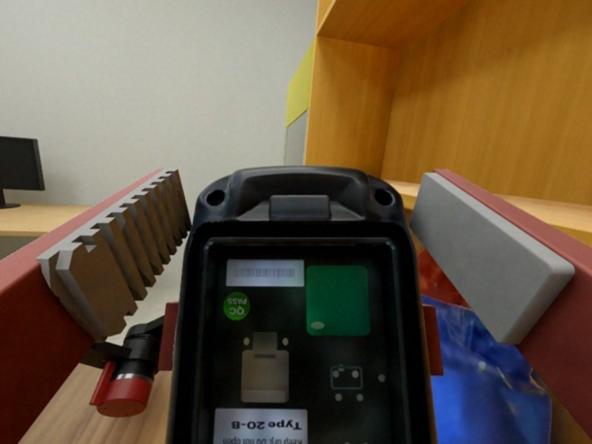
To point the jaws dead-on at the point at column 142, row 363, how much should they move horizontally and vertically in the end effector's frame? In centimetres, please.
left 22.9, down 34.2
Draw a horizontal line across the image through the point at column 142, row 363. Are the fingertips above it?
yes
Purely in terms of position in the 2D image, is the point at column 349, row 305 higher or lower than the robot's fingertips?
lower
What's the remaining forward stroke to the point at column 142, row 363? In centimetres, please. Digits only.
13.6
